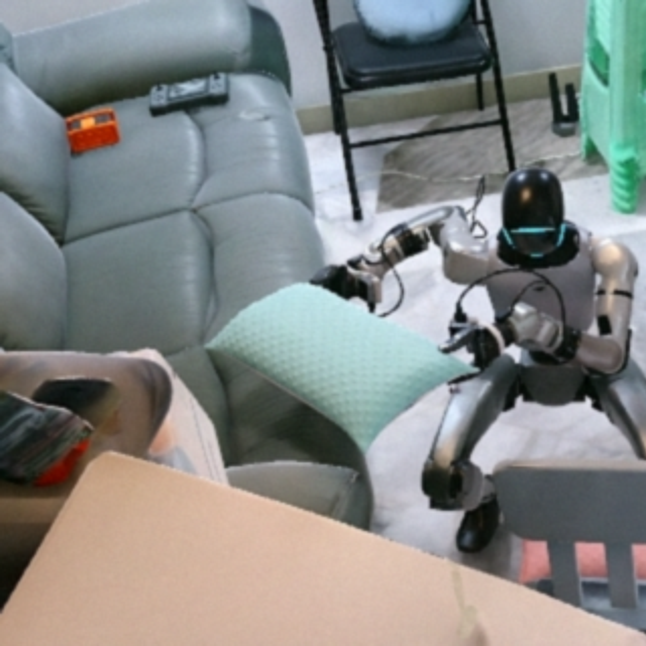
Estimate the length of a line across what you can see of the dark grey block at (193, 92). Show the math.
True size ≈ 19.6 cm
Opposite edges: (149, 101), (230, 85)
Size in the image = √((230 − 149)² + (101 − 85)²) = 83 px
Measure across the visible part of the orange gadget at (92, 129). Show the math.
True size ≈ 11.4 cm
Opposite edges: (68, 136), (116, 124)
Size in the image = √((116 − 68)² + (136 − 124)²) = 49 px
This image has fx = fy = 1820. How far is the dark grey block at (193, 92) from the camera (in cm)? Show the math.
Distance from the camera = focal length × true size / size in the image = 1820 × 19.6 / 83 = 429.8 cm
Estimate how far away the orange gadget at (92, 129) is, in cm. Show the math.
Distance from the camera = focal length × true size / size in the image = 1820 × 11.4 / 49 = 423.4 cm
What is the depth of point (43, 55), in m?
4.412
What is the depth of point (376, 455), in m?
3.939
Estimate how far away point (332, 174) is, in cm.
498.1
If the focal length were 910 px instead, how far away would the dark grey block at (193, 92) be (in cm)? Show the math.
Distance from the camera = focal length × true size / size in the image = 910 × 19.6 / 83 = 214.9 cm
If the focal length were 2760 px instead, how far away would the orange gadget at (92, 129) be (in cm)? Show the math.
Distance from the camera = focal length × true size / size in the image = 2760 × 11.4 / 49 = 642.1 cm
